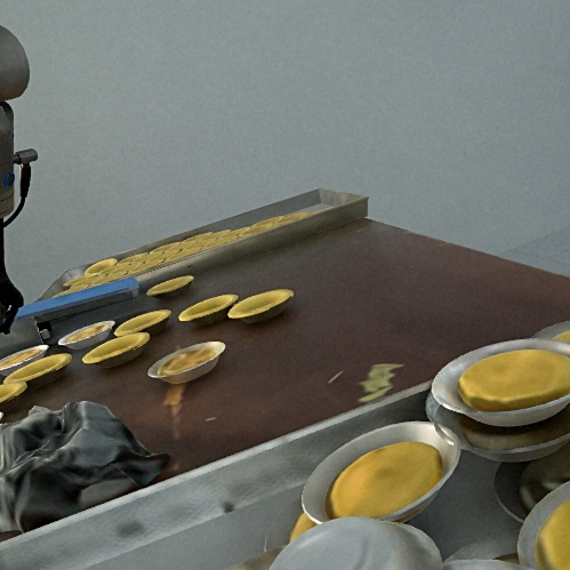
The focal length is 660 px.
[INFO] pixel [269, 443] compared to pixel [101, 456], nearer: pixel [269, 443]
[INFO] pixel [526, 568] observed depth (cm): 21.0
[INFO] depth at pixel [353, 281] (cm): 77.1
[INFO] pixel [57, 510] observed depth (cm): 41.7
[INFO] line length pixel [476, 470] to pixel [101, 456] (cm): 25.0
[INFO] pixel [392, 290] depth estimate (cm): 68.4
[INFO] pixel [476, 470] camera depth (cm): 31.7
